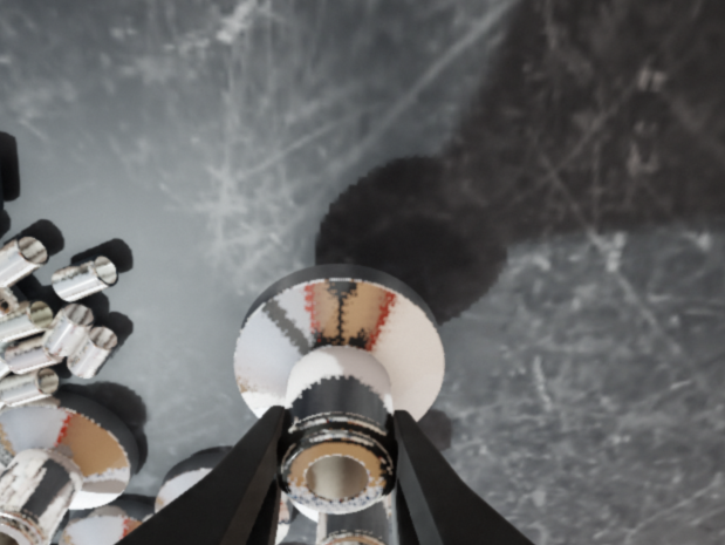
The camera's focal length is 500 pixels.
closer one? the chrome fitting @ (x=306, y=347) / point (x=94, y=421)
the chrome fitting @ (x=306, y=347)
Work out how far point (x=96, y=435) is from the camera's viewpoint. [mm]
180 mm
Based on this photo, what's the distance between point (x=344, y=475) and the chrome fitting @ (x=306, y=347)? [mm]
31 mm
Estimate how far point (x=412, y=297) lies from point (x=94, y=421) in the physical scene. [mm]
134 mm
How far from the camera would you say point (x=412, y=297) is? [mm]
125 mm
